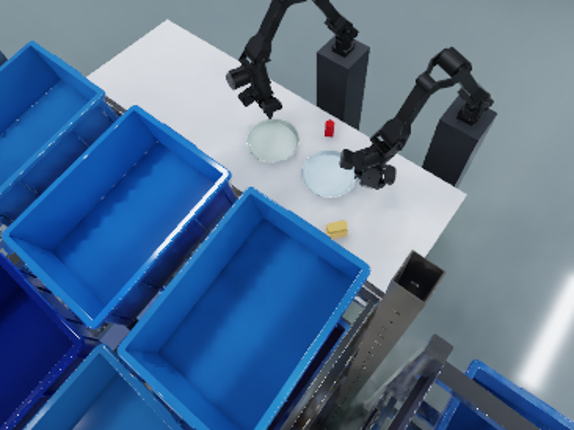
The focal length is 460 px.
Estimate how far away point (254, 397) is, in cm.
107.4
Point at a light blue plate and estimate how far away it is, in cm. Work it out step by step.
Pixel: (320, 167)
Edges: (310, 156), (346, 192)
Span in pixels = √((346 − 310)² + (192 − 156)²) = 51 px
Real span ≈ 17.7 cm
Distance from the camera = focal length × real span / span in pixels = 460 × 17.7 / 51 = 159.6 cm
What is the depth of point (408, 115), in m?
1.212
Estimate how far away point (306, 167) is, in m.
1.524
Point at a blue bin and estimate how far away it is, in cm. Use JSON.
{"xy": [253, 264], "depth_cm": 121.1}
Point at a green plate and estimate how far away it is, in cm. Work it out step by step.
Pixel: (276, 149)
Edges: (246, 141), (299, 141)
Span in pixels = 299 − 246 = 53 px
Real span ≈ 18.4 cm
Distance from the camera = focal length × real span / span in pixels = 460 × 18.4 / 53 = 159.7 cm
